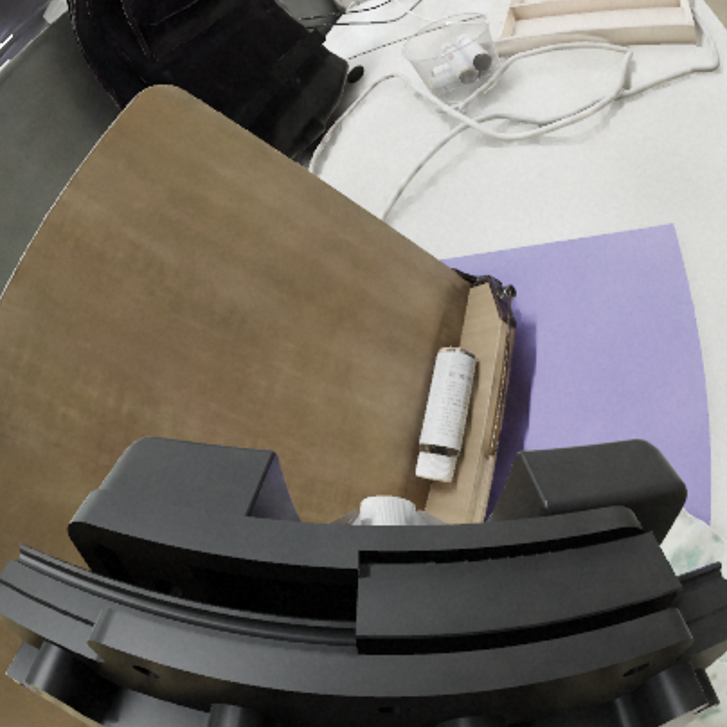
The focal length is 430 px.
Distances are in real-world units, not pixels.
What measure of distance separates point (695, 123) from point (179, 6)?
59.4cm

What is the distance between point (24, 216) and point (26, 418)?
0.44m

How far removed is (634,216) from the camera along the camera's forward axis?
0.27 metres

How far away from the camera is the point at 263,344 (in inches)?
8.01

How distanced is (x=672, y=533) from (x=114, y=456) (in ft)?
0.88

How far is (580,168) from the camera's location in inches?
12.11

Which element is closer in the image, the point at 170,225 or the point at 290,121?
the point at 170,225

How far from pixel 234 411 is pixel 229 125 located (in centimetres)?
14.8

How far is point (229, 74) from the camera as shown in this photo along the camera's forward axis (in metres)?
0.45

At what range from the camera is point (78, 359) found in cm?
15.4

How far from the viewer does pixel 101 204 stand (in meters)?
0.16

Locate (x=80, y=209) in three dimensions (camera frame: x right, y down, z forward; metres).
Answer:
(-0.128, -0.061, 0.154)

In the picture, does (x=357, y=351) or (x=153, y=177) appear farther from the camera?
(x=357, y=351)

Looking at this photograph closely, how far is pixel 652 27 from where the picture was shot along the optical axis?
0.28 metres

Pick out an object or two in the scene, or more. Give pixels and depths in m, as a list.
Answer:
- small bottle (430, 459): 0.233 m
- black backpack (204, 33): 0.410 m
- clear container (472, 58): 0.366 m

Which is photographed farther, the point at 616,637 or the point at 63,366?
the point at 63,366

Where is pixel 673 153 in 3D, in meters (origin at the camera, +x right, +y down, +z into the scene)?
(0.260, -0.164, 0.260)

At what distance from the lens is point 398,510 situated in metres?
0.15
